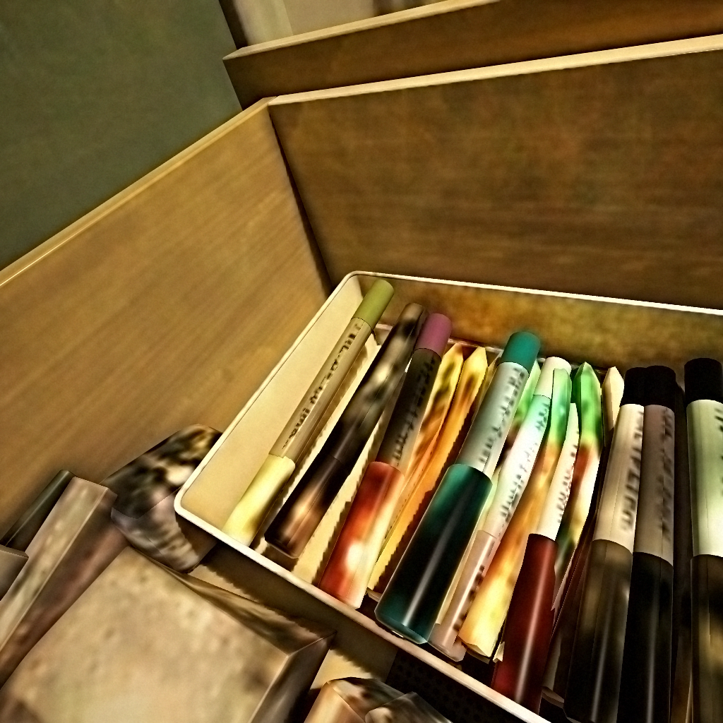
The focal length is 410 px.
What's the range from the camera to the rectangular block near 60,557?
15.0 centimeters
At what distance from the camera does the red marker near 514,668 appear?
12.0 centimeters
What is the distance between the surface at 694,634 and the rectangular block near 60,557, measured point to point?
20.3 centimeters
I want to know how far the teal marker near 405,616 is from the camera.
11.2 centimeters
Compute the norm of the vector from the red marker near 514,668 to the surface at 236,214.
23.0 centimeters
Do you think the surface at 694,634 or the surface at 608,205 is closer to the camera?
the surface at 694,634
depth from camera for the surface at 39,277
15.3 centimeters
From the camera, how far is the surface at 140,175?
23.1 centimeters
